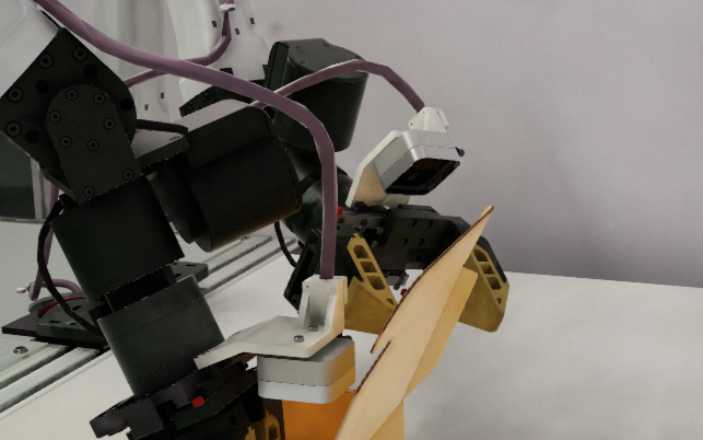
Depth estimate for the point at (136, 15), please. (in centimeters)
Answer:
It's about 99.8 cm away.
From the camera, how far is the point at (267, 83) (centimeters)?
Answer:
About 85.8 cm.
The point at (389, 339): more than 20 cm from the lens or not? Yes or no?
Answer:
yes
What is the distance between the camera and the point at (149, 83) (centimeters)?
Answer:
Roughly 102.1 cm from the viewpoint.
How much distance lies between the point at (267, 83) and the point at (149, 83), point to point (centimeters)?
Answer:
That's roughly 19.8 cm.
If I'm looking through this camera, how far away is the point at (148, 438) (centimeters)?
Answer:
I'd estimate 64.9 cm.
What's the z-distance of the point at (96, 243) from the camera (centimeters)?
Answer:
It's roughly 62.6 cm from the lens.
Where along the depth axis is the point at (201, 285), counting from the camera (centimeters)?
Answer:
Around 120.5 cm.
